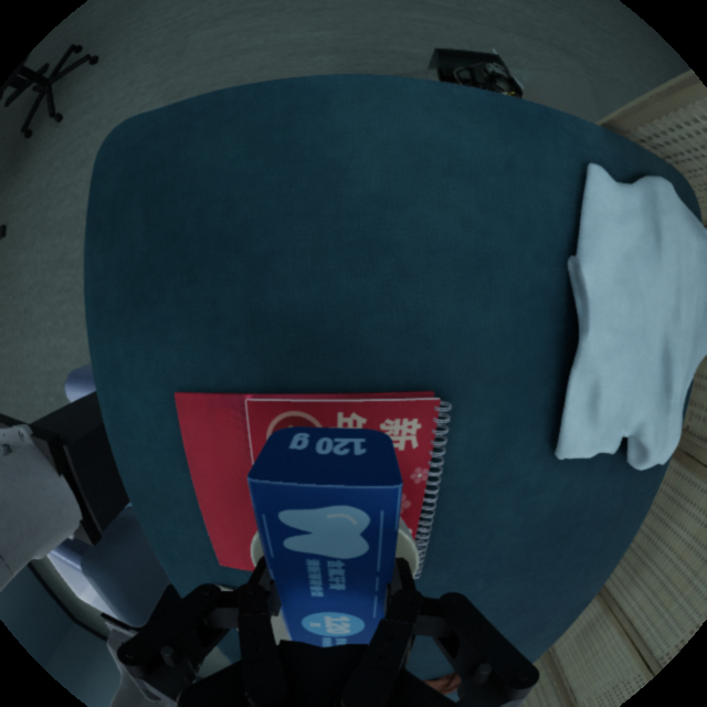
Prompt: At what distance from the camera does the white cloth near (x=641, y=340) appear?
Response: 18.6 cm

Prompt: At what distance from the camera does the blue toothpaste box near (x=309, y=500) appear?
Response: 9.8 cm

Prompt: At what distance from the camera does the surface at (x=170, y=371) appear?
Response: 21.7 cm

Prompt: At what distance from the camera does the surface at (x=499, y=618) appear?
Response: 29.9 cm

